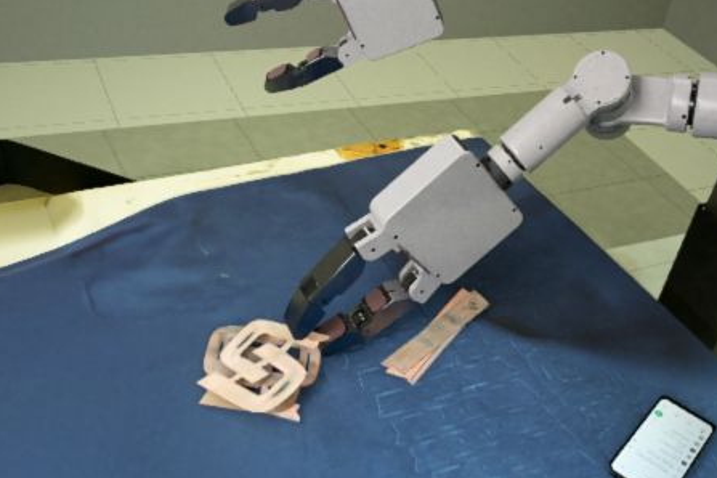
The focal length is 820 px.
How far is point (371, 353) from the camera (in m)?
1.01
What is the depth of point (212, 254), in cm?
109.9
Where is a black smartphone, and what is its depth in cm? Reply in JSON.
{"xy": [674, 430], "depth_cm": 98.0}
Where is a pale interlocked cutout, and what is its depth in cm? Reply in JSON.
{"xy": [218, 379], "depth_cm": 92.5}
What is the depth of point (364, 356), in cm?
100.1
